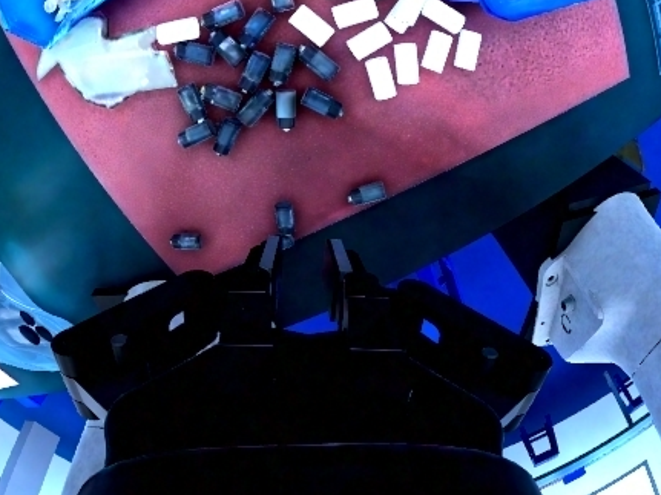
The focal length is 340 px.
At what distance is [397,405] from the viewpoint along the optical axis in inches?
2.28

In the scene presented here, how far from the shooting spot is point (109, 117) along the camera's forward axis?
191mm

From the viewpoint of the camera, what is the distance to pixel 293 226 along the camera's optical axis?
0.816 ft

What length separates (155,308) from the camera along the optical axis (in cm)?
8.6

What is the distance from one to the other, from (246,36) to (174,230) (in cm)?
16.1

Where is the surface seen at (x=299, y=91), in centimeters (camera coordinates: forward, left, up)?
(19.5, 1.8, 9.7)

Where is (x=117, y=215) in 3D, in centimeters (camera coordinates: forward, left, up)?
(24.3, 17.6, 2.2)

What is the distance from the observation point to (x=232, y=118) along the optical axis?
197 mm

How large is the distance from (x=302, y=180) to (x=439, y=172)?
100 mm

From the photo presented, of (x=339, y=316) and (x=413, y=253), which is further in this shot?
(x=413, y=253)

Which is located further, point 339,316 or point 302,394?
point 339,316

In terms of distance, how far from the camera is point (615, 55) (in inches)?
7.08

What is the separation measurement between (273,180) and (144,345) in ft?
0.550

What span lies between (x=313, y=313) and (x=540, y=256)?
0.850 ft

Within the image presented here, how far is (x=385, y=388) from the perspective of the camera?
0.060 metres

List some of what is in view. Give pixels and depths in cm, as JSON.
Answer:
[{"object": "irregular flat scrap", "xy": [121, 42], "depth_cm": 15.8}]

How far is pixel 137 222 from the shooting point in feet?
0.809

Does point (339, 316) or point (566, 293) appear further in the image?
point (566, 293)
